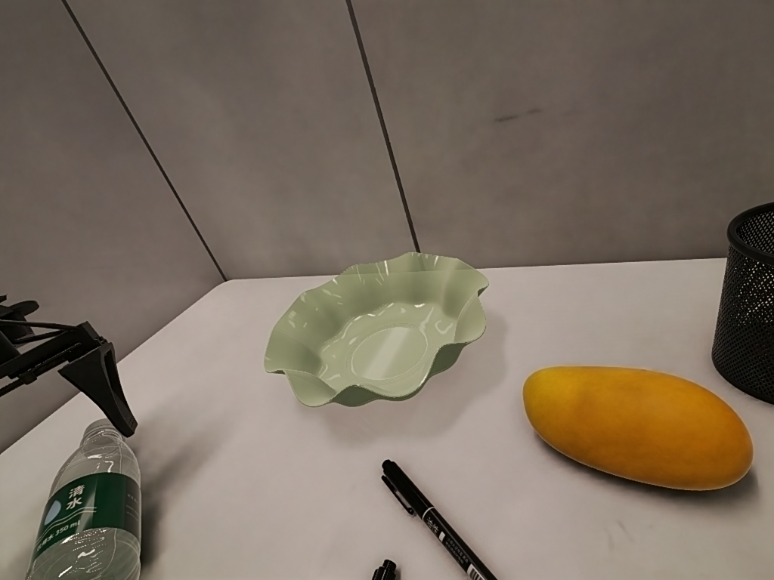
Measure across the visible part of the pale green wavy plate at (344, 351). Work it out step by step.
Real size ≈ 20.2 cm
Opposite edges: (263, 359), (482, 308)
Size in the image = √((482 - 263)² + (359 - 308)²) = 225 px
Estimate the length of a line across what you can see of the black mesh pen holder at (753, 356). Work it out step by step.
Real size ≈ 11.6 cm
Opposite edges: (742, 212), (742, 391)
Size in the image = 391 - 212 = 179 px
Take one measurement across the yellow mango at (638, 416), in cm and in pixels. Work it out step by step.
Real size ≈ 6.3 cm
Opposite edges: (626, 478), (648, 370)
Size in the image = √((648 - 626)² + (478 - 370)²) = 110 px
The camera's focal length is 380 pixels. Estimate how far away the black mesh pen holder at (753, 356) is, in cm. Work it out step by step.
Depth = focal length × real size / size in the image = 380 × 11.6 / 179 = 24.6 cm
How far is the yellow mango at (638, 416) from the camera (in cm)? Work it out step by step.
Depth = focal length × real size / size in the image = 380 × 6.3 / 110 = 21.8 cm
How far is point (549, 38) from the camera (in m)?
0.329
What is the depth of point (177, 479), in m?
0.335
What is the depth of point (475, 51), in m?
0.356
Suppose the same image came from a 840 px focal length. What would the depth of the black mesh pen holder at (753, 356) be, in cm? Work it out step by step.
Depth = focal length × real size / size in the image = 840 × 11.6 / 179 = 54.4 cm
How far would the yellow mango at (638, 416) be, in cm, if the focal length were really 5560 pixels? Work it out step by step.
Depth = focal length × real size / size in the image = 5560 × 6.3 / 110 = 318.4 cm
